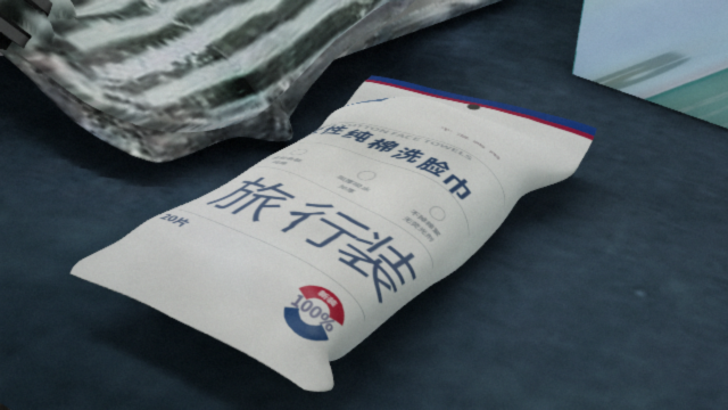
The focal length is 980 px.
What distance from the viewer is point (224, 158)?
459 millimetres

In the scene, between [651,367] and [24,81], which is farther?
[24,81]

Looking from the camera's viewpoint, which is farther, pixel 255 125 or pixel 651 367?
pixel 255 125

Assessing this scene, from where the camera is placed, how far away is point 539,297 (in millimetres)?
381

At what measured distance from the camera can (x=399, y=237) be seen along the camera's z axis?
13.64 inches

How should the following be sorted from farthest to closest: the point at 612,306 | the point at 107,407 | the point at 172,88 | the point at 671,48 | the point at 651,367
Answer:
the point at 671,48
the point at 172,88
the point at 612,306
the point at 651,367
the point at 107,407

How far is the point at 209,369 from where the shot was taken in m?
0.339

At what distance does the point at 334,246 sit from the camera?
0.332m

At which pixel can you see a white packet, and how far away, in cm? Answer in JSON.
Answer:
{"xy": [257, 273], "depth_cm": 32.1}

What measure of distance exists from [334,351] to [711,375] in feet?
0.457

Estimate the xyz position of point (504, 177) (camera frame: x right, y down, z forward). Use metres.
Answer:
(0.056, -0.011, 0.390)

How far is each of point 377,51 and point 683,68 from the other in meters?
0.170

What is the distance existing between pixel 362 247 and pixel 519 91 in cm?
22.7

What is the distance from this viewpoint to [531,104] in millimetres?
520

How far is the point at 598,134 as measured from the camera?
1.622 ft

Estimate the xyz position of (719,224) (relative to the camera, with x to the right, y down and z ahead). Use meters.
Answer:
(0.156, 0.009, 0.430)

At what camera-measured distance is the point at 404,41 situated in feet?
1.908

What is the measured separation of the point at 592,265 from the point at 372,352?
10.7 centimetres
